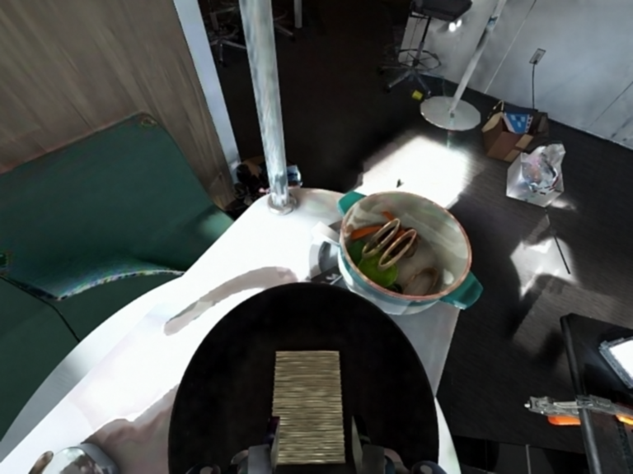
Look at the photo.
In the tool frame, the up-or-down offset from the tool line to the thin beige ring at column 396, row 220 is 5.9 inches up.
To land the fingertips on the beige oval ring at column 382, row 268, translate the gripper 2.6 inches right, 3.9 inches up and 3.4 inches forward.
Centering the tool tip on the thin beige ring at column 396, row 220 calls for a sideways translation of 3.4 inches right.
